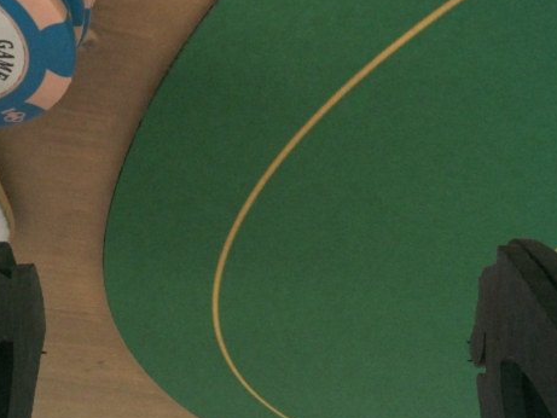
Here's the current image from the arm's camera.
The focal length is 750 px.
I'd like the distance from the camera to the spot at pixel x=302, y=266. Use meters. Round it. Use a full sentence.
The z-distance from the camera to the spot at pixel x=302, y=266 is 0.23 m.
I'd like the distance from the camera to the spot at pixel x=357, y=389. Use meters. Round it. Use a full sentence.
The z-distance from the camera to the spot at pixel x=357, y=389 is 0.32 m.
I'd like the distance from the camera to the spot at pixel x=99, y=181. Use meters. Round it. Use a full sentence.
The z-distance from the camera to the spot at pixel x=99, y=181 is 0.20 m.
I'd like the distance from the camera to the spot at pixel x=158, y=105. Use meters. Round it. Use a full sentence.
The z-distance from the camera to the spot at pixel x=158, y=105 is 0.17 m.
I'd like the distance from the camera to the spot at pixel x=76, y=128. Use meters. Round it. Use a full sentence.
The z-distance from the camera to the spot at pixel x=76, y=128 is 0.18 m.
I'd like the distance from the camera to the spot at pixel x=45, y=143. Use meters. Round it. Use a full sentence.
The z-distance from the camera to the spot at pixel x=45, y=143 is 0.19 m.
